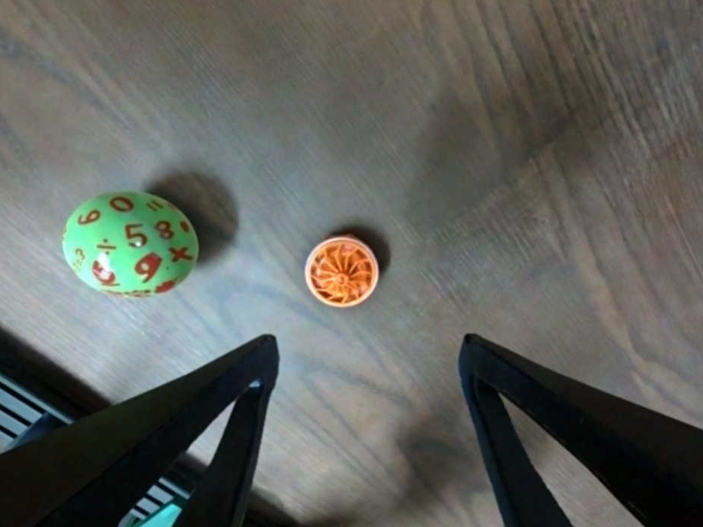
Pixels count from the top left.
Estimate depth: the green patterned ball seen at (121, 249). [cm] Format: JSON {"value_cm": 15}
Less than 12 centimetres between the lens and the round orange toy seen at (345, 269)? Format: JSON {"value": false}
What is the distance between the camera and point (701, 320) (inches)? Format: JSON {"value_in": 9}
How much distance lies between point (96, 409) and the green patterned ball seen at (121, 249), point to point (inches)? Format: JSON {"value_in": 8}
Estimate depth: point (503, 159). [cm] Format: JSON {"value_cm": 20}
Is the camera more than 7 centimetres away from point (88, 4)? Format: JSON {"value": true}
